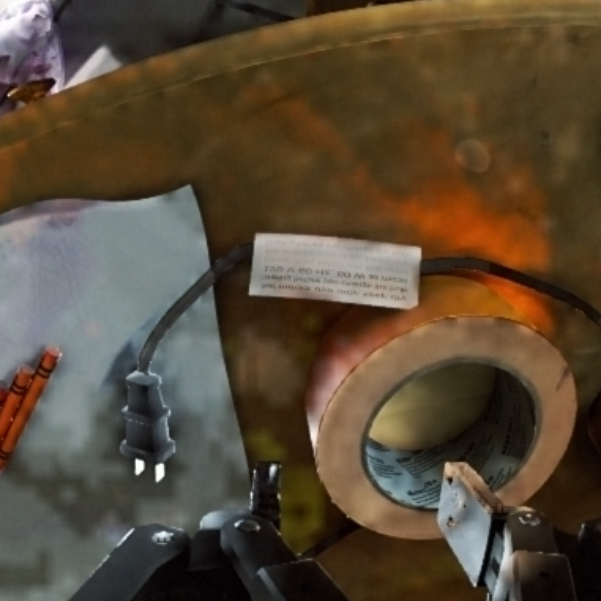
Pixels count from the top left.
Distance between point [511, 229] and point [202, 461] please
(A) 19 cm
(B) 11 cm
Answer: A
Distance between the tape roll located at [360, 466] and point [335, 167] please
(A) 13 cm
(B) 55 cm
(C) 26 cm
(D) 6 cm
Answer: A
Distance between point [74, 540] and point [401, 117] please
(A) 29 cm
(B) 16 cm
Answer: A
